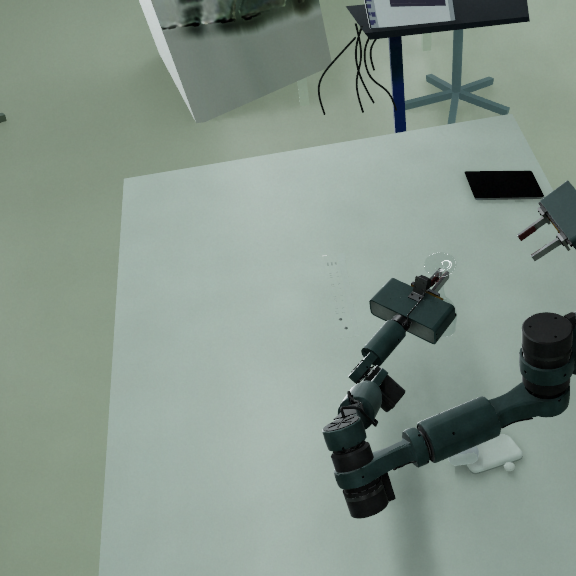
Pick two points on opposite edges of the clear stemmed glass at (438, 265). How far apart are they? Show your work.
Actual size: about 6.6 cm
Endpoints: (424, 265), (457, 265)
Apparent size = 457 - 424 = 33 px
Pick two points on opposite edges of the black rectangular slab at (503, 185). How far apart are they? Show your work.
Actual size: about 19.6 cm
Endpoints: (469, 185), (539, 185)
Apparent size = 539 - 469 = 70 px
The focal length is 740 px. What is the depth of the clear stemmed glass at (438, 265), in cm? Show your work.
Distance from the camera = focal length * actual size / apparent size = 740 * 6.6 / 33 = 148.0 cm
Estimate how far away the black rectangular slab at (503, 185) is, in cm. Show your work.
Distance from the camera = focal length * actual size / apparent size = 740 * 19.6 / 70 = 207.2 cm
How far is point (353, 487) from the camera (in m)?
1.057
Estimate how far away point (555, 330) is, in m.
1.087
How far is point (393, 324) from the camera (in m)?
1.405
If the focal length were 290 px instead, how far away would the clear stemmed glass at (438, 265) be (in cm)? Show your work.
Distance from the camera = focal length * actual size / apparent size = 290 * 6.6 / 33 = 58.0 cm
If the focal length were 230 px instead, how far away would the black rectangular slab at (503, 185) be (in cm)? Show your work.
Distance from the camera = focal length * actual size / apparent size = 230 * 19.6 / 70 = 64.4 cm
